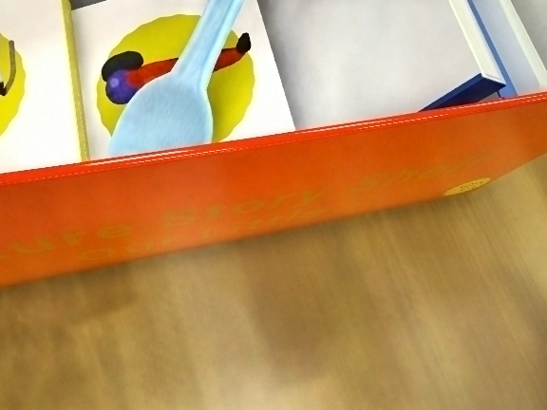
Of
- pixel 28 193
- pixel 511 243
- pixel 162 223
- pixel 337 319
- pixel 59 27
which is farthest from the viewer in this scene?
pixel 511 243

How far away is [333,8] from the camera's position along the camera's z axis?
0.139m

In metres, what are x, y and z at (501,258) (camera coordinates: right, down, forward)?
(0.106, 0.025, 0.203)

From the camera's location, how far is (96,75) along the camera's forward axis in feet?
0.499

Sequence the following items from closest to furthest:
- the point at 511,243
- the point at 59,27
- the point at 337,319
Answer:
the point at 59,27, the point at 337,319, the point at 511,243

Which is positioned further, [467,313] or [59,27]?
[467,313]

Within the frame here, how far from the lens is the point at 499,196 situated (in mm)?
214

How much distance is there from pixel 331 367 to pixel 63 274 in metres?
0.111

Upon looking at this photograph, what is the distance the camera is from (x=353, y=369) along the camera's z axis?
17.1 centimetres

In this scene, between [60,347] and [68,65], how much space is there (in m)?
0.102

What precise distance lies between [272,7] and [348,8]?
40mm

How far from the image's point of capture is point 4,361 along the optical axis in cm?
14.5

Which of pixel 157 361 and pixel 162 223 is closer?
pixel 162 223

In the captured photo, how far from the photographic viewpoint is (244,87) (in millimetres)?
147

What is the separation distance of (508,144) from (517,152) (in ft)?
0.058

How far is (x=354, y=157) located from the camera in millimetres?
111

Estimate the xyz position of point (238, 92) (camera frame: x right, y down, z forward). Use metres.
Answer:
(-0.012, -0.039, 0.147)

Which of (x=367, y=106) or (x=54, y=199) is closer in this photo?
(x=54, y=199)

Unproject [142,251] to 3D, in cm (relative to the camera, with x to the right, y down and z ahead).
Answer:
(-4.8, 1.7, 15.2)

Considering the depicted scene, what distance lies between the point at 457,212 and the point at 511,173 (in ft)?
0.133

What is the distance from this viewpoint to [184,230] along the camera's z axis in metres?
0.138

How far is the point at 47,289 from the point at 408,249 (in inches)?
5.98

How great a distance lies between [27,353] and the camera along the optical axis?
0.483 ft
